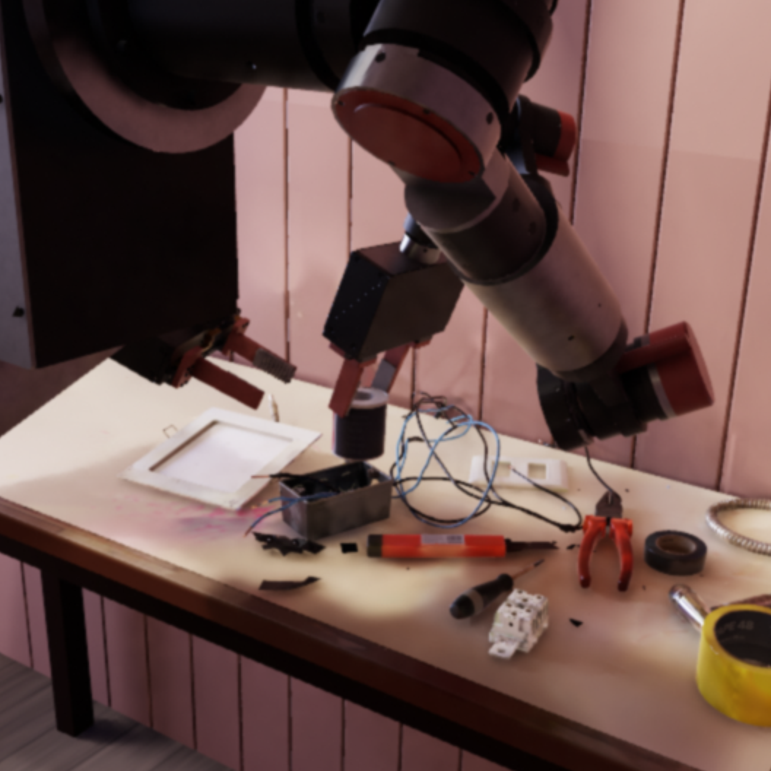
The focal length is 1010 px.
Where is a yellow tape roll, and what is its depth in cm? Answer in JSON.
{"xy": [751, 700], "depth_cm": 81.0}
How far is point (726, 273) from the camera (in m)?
1.16
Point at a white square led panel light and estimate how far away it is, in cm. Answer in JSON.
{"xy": [229, 444], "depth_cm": 122.2}
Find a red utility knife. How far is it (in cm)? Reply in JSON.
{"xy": [397, 551], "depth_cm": 103.0}
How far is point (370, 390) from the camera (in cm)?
99.7
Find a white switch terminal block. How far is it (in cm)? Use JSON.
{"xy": [505, 633], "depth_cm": 89.8}
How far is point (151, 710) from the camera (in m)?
1.91
